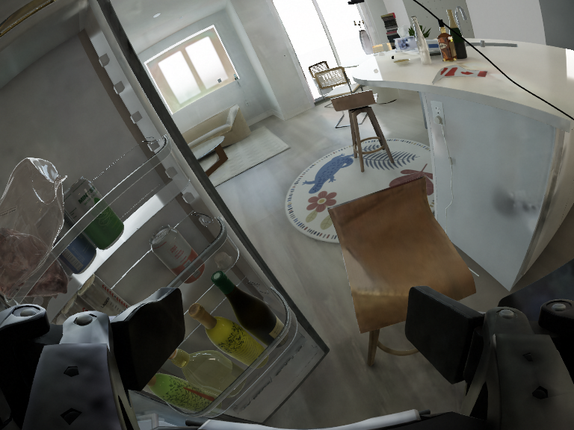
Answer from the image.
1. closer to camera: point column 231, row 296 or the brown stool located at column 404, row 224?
point column 231, row 296
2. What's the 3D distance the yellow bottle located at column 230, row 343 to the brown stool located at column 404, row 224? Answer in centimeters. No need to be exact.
65 cm
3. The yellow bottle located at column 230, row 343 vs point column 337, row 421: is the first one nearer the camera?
yes
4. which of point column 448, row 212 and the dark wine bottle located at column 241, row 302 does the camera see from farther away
point column 448, row 212
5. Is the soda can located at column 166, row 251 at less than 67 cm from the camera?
yes
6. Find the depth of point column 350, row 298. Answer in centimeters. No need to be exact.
130 cm
